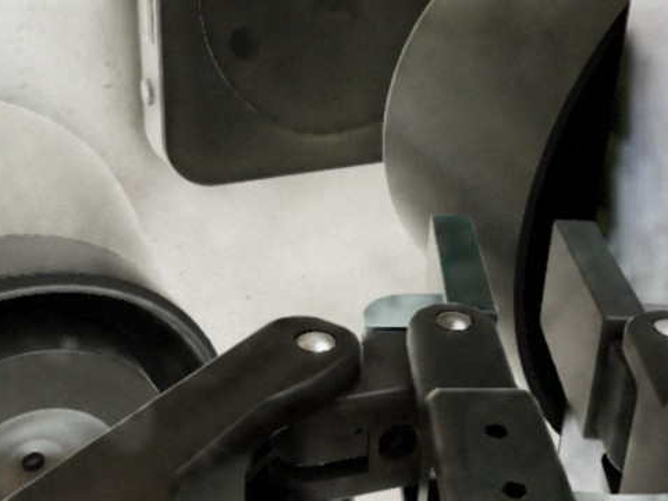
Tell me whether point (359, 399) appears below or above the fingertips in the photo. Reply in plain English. In the photo, point (359, 399) is below the fingertips.
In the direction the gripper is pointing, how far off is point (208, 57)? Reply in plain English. 25.9 centimeters from the fingertips.
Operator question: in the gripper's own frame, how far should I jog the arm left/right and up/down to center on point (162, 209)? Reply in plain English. The sideways and vertical offset from the gripper's axis to point (162, 209) is 12.3 centimeters to the left and 10.6 centimeters down.
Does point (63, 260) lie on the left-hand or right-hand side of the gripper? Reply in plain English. Looks like left.
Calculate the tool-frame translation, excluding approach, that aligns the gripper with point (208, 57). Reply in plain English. The in-plane displacement from the gripper axis to point (208, 57) amounts to 9.0 centimeters to the left and 2.2 centimeters down.
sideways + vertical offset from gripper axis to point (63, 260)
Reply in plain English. The gripper should go 11.4 centimeters to the left and 4.7 centimeters down.
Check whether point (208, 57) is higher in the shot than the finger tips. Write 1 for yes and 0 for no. 1.
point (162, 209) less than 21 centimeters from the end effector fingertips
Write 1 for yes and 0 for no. 0
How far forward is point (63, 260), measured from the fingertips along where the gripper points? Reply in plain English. 10.6 centimeters along the approach axis.
